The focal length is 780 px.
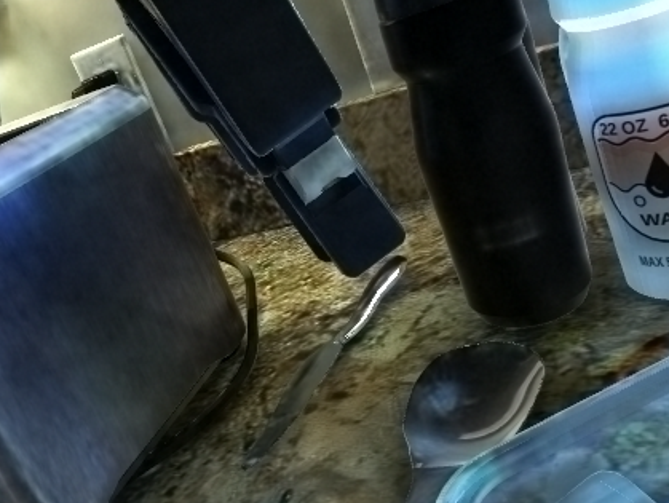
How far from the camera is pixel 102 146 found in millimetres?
428

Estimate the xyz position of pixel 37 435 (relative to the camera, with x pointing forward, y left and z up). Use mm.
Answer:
(354, 140, -87)

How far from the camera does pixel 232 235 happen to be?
0.784 meters

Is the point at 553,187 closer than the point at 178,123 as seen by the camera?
Yes

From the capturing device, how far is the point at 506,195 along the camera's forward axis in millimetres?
403

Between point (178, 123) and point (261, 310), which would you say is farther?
point (178, 123)

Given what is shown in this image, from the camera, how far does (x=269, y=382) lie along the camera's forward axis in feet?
1.587

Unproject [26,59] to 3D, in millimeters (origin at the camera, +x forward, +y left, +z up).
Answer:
(801, 327, 204)

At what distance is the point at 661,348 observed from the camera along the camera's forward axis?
0.386 metres

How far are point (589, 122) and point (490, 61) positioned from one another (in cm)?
5.8

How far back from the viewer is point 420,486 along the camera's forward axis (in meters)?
0.328

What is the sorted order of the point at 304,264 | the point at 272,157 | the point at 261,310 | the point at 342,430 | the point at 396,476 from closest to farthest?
the point at 272,157 → the point at 396,476 → the point at 342,430 → the point at 261,310 → the point at 304,264

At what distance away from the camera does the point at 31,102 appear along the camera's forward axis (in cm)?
82.5

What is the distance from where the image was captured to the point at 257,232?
2.532 feet

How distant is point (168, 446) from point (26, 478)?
0.342 ft

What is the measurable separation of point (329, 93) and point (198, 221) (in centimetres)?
32.8

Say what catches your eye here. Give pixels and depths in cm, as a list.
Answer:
- power cord (219,404): 46.5 cm
- dinner knife (318,366): 47.3 cm
- black bottle (475,133): 39.4 cm
- white water bottle (644,87): 36.9 cm

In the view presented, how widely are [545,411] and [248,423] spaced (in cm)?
16.7
